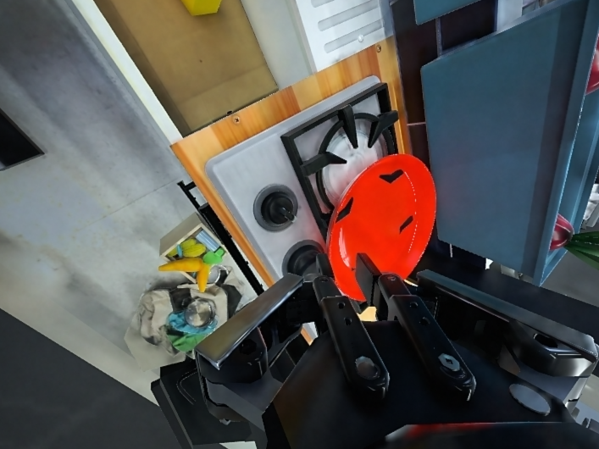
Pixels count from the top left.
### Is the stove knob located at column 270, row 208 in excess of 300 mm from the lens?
No

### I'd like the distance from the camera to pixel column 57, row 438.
Looks like 684 mm.

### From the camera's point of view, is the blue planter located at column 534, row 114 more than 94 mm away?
Yes

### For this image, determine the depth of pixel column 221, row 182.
About 196 mm from the camera.

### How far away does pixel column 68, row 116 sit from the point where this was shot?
534 mm or so.

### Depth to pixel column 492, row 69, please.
The depth is 186 mm.

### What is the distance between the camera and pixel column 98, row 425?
Looks like 737 mm.

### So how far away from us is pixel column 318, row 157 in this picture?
218 mm.

